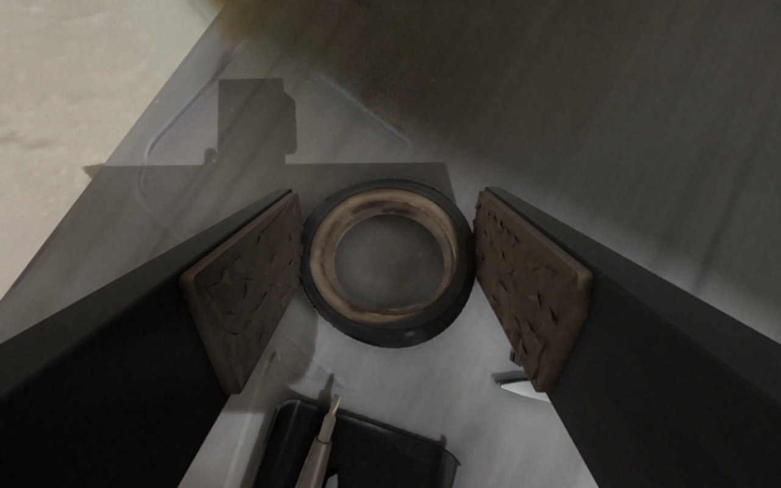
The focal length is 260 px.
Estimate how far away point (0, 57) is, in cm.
12.5
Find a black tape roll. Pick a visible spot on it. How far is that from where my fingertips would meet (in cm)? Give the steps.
Where the fingertips would meet: pixel (388, 230), depth ≈ 8.1 cm
Black tape roll: pixel (341, 203), depth ≈ 7.9 cm
Forward = object depth - fingertip depth = 7.9 - 8.1 = -0.2 cm
Right of the fingertips ≈ -1.4 cm
Down from the fingertips ≈ -0.8 cm
Straight-line distance = sqrt(forward^2 + right^2 + down^2) = sqrt((-0.2)^2 + (-1.4)^2 + (-0.8)^2) = 1.6 cm
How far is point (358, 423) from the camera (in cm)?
9.7
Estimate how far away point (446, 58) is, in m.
0.12
